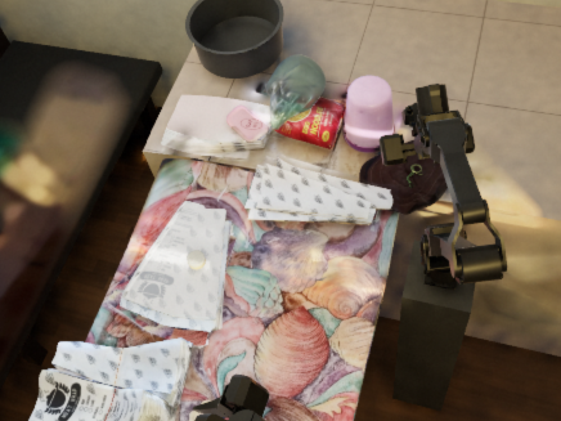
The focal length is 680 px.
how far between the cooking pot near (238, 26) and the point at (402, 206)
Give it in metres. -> 0.74m
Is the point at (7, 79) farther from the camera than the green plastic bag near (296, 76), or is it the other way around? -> the point at (7, 79)
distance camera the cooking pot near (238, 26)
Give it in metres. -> 1.90m
